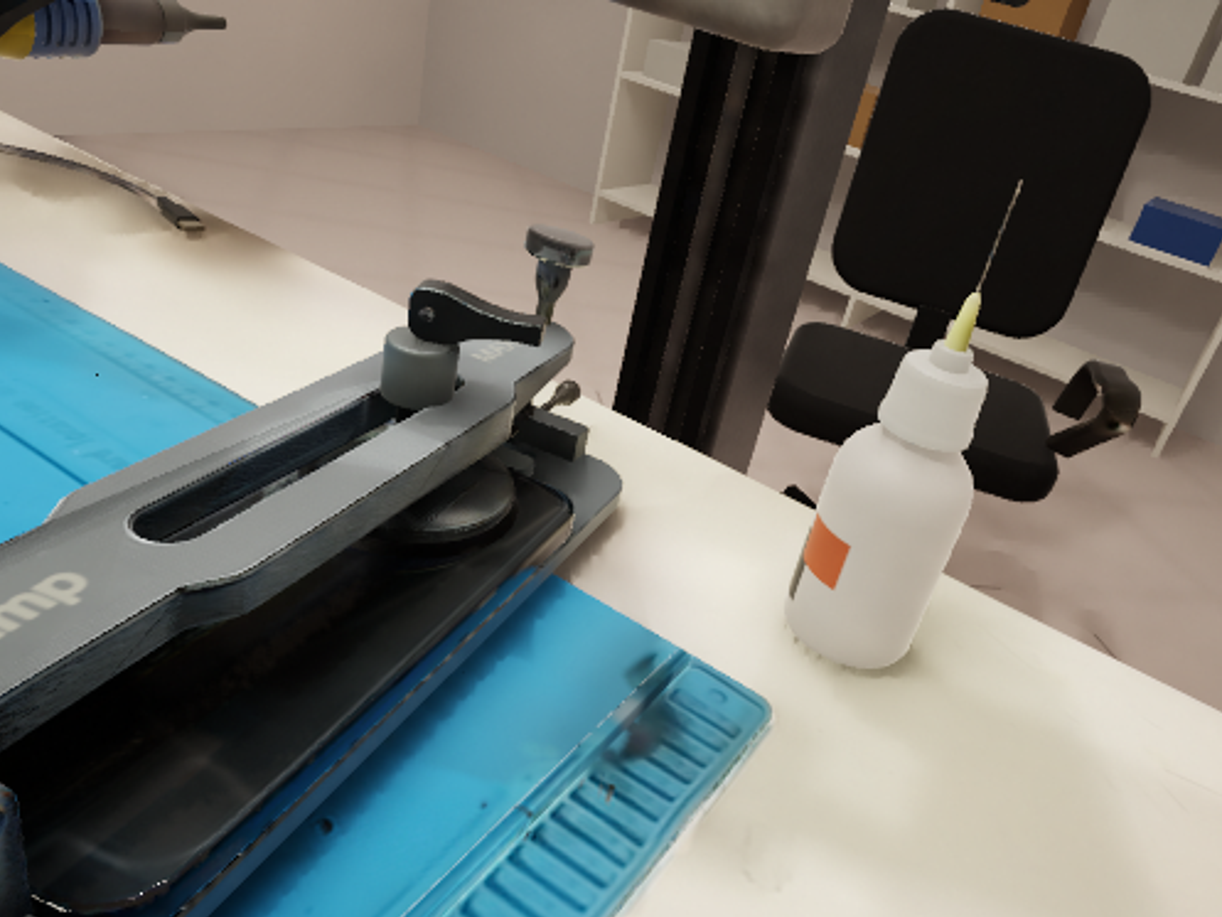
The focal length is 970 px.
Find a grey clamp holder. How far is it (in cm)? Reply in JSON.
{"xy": [421, 490], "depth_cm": 20.8}
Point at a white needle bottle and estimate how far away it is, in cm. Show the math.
Pixel: (864, 539)
Edges: (811, 525), (941, 574)
Apparent span = √((941 − 811)² + (574 − 525)²) = 139 px
Actual span ≈ 3.4 cm
Depth = focal length × actual span ÷ apparent span = 970 × 3.4 ÷ 139 = 23.7 cm
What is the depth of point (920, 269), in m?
1.708
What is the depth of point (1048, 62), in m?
1.568
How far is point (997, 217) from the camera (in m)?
1.656
